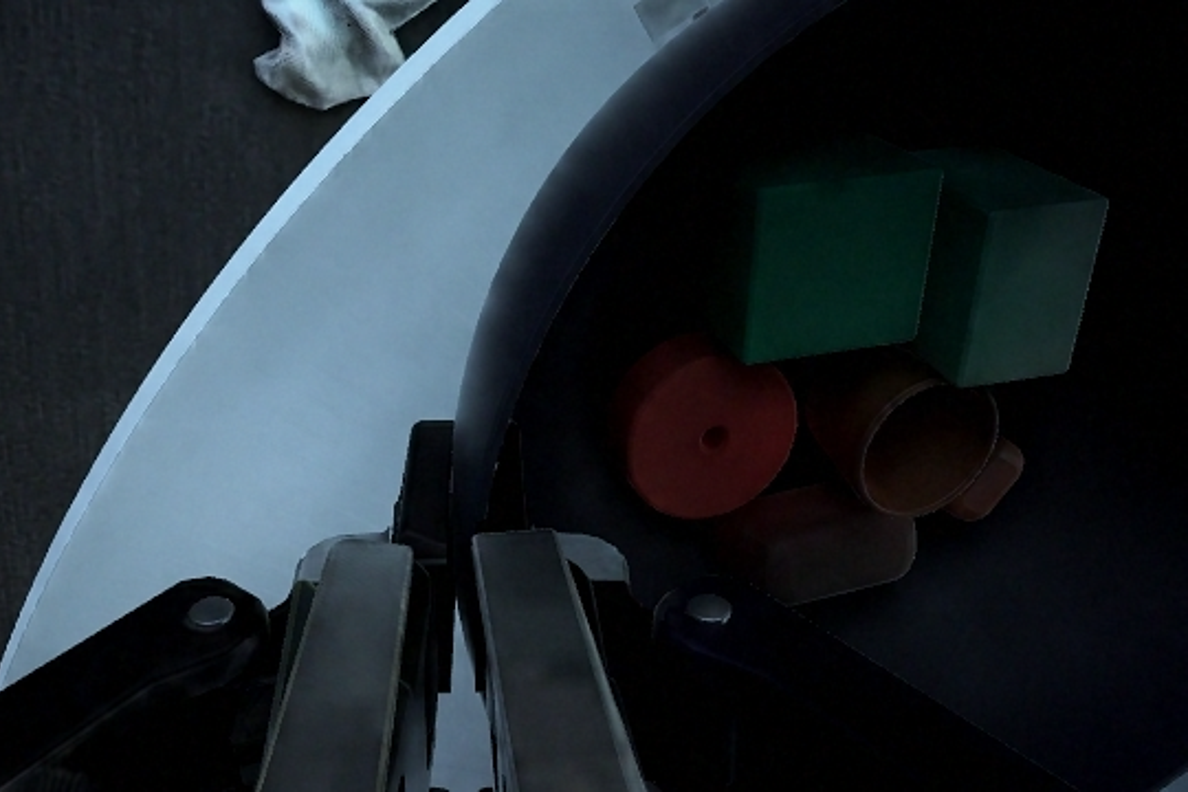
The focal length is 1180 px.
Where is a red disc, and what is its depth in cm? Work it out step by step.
Pixel: (731, 412)
Endpoints: (637, 360), (764, 488)
Size in the image = √((764 - 637)² + (488 - 360)²) = 180 px
Real size ≈ 3.6 cm
Depth = focal length · real size / size in the image = 1180 · 3.6 / 180 = 23.6 cm
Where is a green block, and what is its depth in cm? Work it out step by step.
Pixel: (852, 212)
Endpoints: (691, 259), (932, 235)
Size in the image = √((932 - 691)² + (259 - 235)²) = 242 px
Real size ≈ 4.0 cm
Depth = focal length · real size / size in the image = 1180 · 4.0 / 242 = 19.5 cm
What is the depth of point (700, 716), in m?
0.13
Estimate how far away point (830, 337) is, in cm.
20.0
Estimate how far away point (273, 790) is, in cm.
9.3
